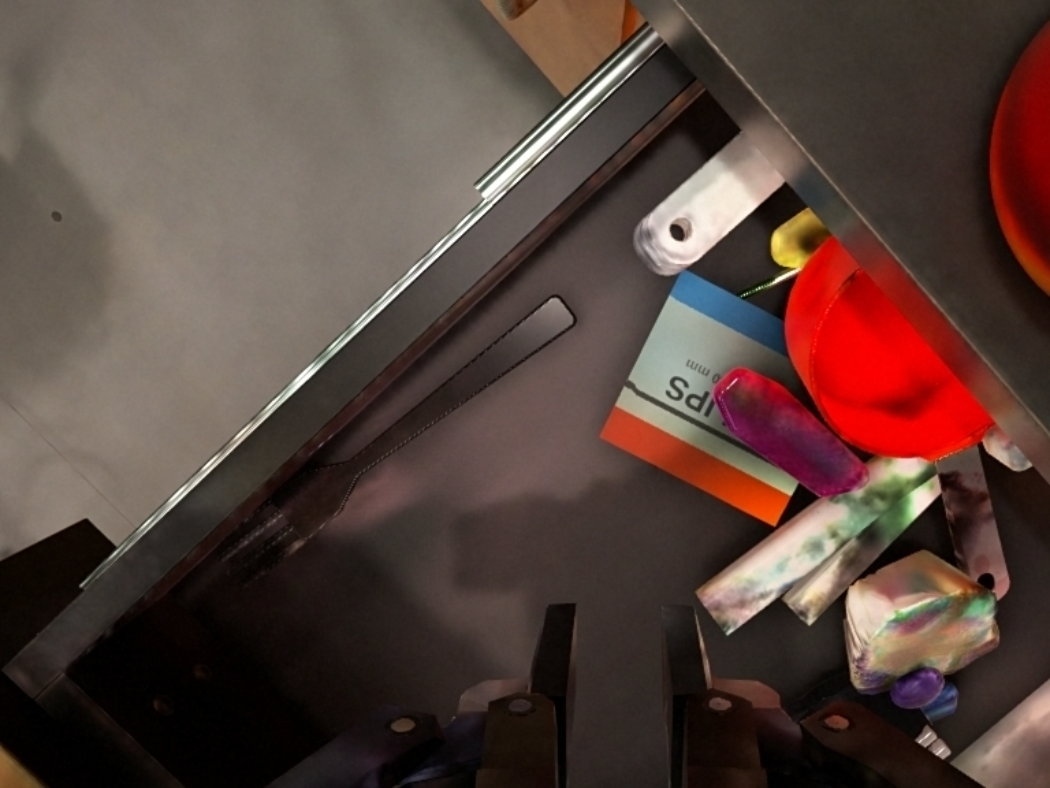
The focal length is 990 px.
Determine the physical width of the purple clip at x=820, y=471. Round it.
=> Around 2 cm
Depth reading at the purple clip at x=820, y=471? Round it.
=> Around 33 cm
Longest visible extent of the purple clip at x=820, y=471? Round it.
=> Around 6 cm
